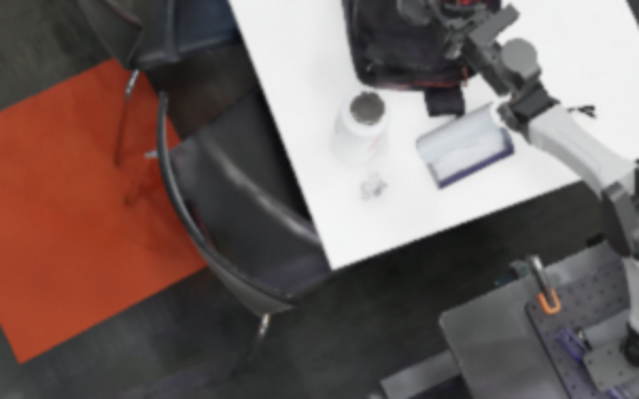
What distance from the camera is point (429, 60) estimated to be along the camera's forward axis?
6.510 feet

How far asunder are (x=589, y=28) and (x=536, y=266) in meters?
0.548

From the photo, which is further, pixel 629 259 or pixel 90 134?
pixel 90 134

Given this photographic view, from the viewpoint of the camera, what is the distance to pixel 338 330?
270.7 cm

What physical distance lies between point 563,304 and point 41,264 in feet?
4.413

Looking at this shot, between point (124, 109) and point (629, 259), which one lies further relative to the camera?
point (124, 109)

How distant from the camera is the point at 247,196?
2.293 m

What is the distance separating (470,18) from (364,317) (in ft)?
3.841

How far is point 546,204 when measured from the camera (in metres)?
2.841

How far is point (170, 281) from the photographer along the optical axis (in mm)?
2686

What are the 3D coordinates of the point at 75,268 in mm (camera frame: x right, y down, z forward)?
(-614, 174, 2666)

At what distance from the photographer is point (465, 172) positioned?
2048 millimetres

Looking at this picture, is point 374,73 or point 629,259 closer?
point 629,259

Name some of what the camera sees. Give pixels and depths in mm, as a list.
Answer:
- spectacle case (440, 153): 2068 mm
- white water bottle (351, 147): 1942 mm

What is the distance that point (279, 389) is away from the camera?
2.659 m

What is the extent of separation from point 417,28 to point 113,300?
1126 millimetres

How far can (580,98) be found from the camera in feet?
6.996

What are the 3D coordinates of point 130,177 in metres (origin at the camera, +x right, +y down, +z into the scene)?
(-0.487, -0.057, 2.733)
